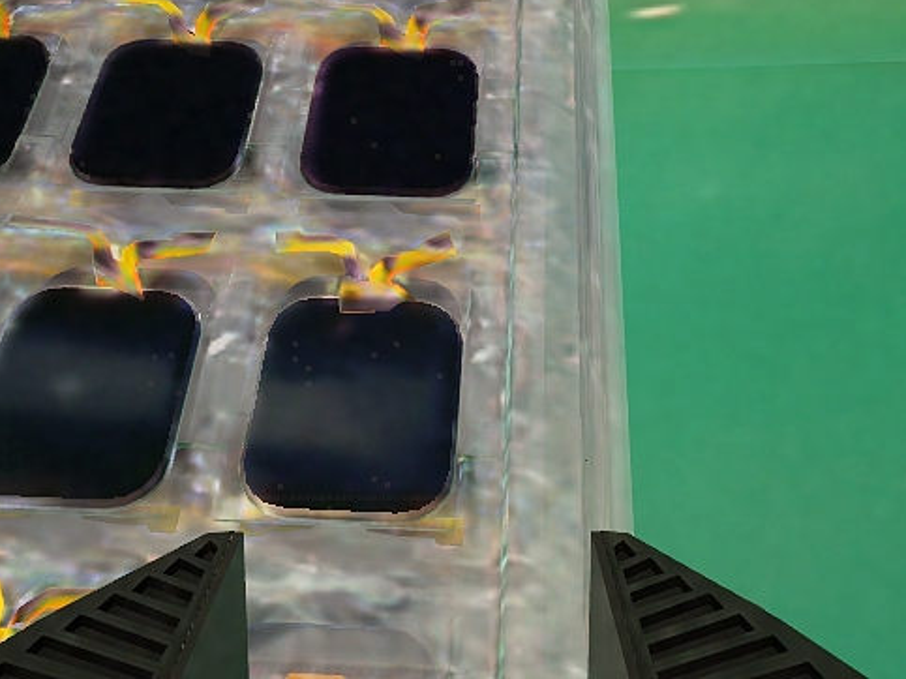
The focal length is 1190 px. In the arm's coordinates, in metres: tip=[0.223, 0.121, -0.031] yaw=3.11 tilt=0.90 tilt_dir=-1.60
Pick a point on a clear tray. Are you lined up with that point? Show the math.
Clear tray: pixel (550, 220)
Where the gripper would land if it went straight down: below the picture
Offset right in the picture ≈ 0.022 m
Offset up in the picture ≈ 0.094 m
Picture right, in the arm's axes = (cos(yaw), sin(yaw)) = (cos(3.11), sin(3.11)) = (-1.000, 0.032)
Picture up, in the arm's axes = (-sin(yaw), cos(yaw)) = (-0.032, -1.000)
Move = offset right × picture right + offset up × picture up = 0.022 × (-1.000, 0.032) + 0.094 × (-0.032, -1.000) = (-0.025, -0.093) m
Target = tip + move = (0.223, 0.121) + (-0.025, -0.093) = (0.198, 0.028) m
Distance to move = √((-0.025)² + (-0.093)²) = 0.096 m
Lined up (within 0.02 m)? 0.096 ≥ 0.02, so no
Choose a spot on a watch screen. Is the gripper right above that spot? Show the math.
Watch screen: pixel (109, 437)
Where the gripper would land if it went straight down: below the picture
Offset right in the picture ≈ -0.055 m
Offset up in the picture ≈ 0.048 m
Picture right, in the arm's axes = (cos(yaw), sin(yaw)) = (cos(3.11), sin(3.11)) = (-1.000, 0.032)
Picture up, in the arm's axes = (-sin(yaw), cos(yaw)) = (-0.032, -1.000)
Move = offset right × picture right + offset up × picture up = -0.055 × (-1.000, 0.032) + 0.048 × (-0.032, -1.000) = (0.053, -0.050) m
Target = tip + move = (0.223, 0.121) + (0.053, -0.050) = (0.276, 0.071) m
Distance to move = √(0.053² + (-0.050)²) = 0.073 m
Lined up (within 0.02 m)? 0.073 ≥ 0.02, so no
